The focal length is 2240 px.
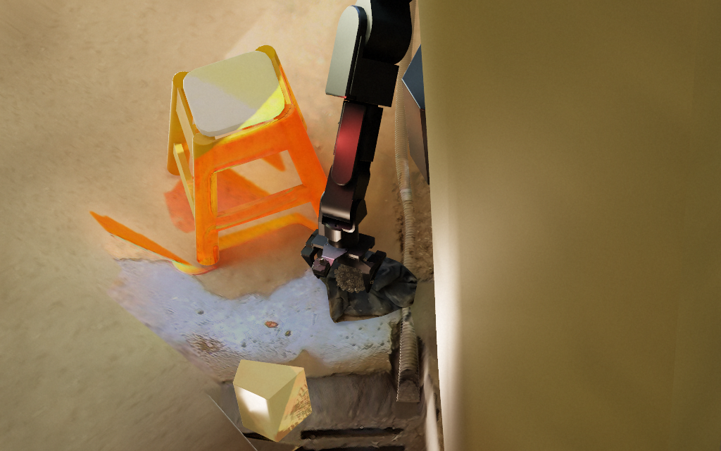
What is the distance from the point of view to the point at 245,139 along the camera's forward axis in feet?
13.454

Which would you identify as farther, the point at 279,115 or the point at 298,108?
the point at 298,108

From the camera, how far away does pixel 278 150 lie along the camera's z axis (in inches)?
162.96

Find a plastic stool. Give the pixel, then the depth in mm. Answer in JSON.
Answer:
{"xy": [257, 80], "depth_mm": 4152}

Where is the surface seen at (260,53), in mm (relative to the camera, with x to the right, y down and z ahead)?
(-188, -321, 4198)

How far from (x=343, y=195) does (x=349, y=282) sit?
0.188m

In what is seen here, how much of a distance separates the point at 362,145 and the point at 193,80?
14.57 inches

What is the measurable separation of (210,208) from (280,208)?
13.9 cm

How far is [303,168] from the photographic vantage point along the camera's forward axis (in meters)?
4.176

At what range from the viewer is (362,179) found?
13.271 ft

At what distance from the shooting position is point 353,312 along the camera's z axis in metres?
4.129

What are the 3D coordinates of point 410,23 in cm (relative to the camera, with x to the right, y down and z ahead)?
(9.0, -36.2, 402.9)

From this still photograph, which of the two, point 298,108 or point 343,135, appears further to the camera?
point 298,108

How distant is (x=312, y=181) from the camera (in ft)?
13.771

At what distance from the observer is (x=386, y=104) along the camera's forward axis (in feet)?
13.206

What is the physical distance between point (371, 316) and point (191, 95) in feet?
1.721

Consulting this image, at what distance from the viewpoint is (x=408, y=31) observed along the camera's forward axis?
4.020m
